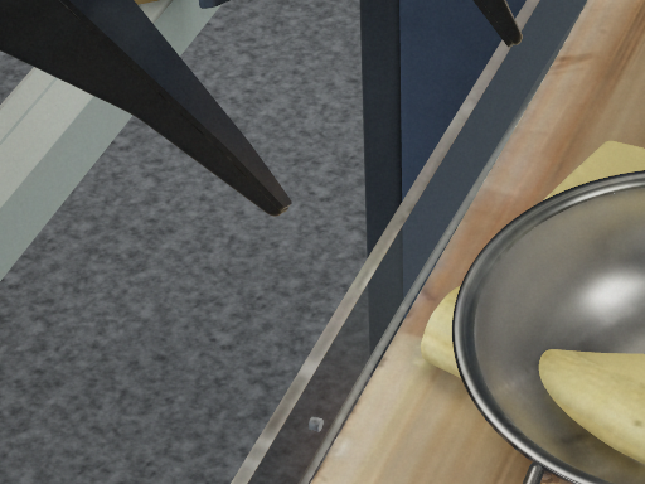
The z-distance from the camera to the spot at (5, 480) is 1.23 meters.
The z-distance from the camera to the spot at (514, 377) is 0.42 meters.
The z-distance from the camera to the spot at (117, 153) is 1.46 meters.
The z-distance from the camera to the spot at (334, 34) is 1.57 meters.
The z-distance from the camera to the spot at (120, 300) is 1.35 meters.
